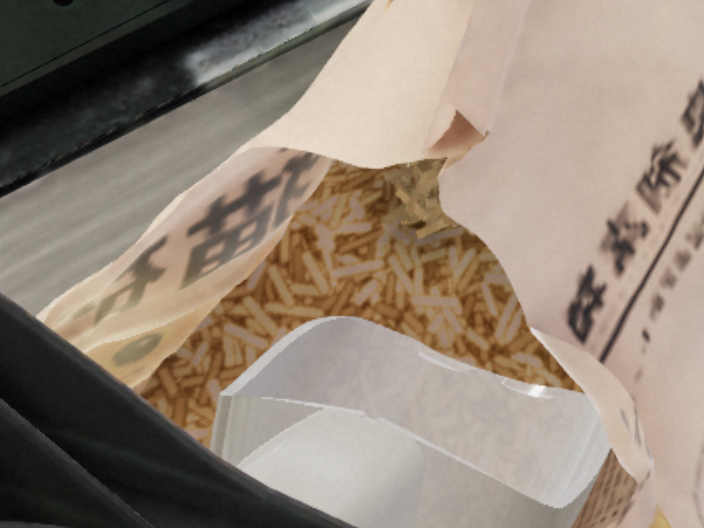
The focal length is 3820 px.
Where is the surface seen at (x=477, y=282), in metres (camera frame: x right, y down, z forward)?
(0.025, 0.004, 0.764)

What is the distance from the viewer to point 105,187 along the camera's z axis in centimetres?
83.4

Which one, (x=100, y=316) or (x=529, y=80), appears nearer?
(x=529, y=80)

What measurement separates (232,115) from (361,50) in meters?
0.262

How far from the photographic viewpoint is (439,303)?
76.0cm

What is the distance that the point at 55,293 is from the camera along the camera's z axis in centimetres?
82.0

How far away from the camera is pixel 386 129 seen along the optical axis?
567mm

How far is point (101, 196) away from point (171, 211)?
245mm

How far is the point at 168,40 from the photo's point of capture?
0.849 meters

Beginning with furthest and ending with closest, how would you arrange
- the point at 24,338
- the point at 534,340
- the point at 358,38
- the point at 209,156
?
1. the point at 209,156
2. the point at 534,340
3. the point at 358,38
4. the point at 24,338

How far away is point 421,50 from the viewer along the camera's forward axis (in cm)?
57.2

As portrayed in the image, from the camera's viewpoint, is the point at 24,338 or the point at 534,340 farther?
the point at 534,340

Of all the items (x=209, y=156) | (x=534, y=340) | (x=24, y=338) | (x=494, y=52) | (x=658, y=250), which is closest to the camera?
(x=24, y=338)

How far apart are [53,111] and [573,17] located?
0.276 m

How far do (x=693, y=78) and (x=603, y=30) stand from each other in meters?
0.027

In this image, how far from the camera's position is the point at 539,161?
0.585 metres

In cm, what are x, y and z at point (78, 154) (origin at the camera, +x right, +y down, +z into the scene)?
(-6.0, -2.4, 83.7)

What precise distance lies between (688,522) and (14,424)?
183 millimetres

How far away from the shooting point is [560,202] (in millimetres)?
594

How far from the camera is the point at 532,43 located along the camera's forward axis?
57.3 cm

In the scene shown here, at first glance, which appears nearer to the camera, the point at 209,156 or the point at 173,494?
the point at 173,494

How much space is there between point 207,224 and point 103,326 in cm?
3.1

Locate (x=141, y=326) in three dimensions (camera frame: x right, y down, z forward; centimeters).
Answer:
(-3.6, 1.1, 66.1)
